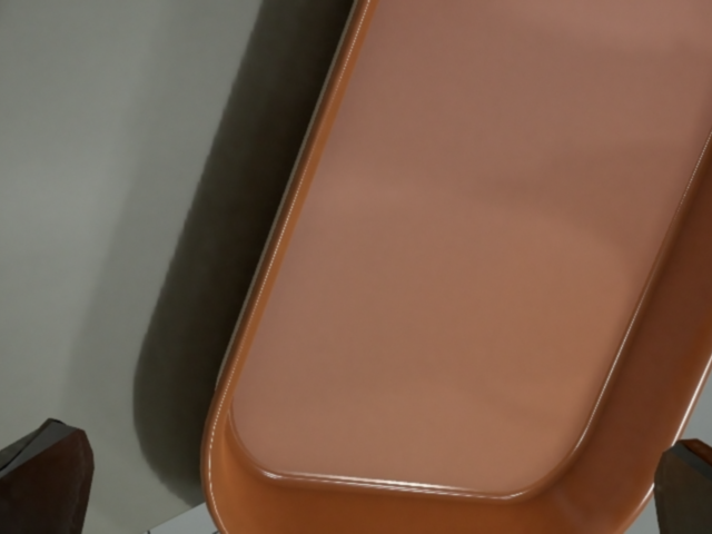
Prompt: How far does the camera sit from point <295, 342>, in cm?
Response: about 32.6 centimeters

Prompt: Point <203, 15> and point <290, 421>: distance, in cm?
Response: about 14.3 centimeters

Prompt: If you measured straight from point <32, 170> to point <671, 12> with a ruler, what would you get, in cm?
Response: about 25.1 centimeters

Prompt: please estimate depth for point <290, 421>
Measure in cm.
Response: about 33.6 centimeters

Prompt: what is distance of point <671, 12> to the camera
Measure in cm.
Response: about 37.4 centimeters

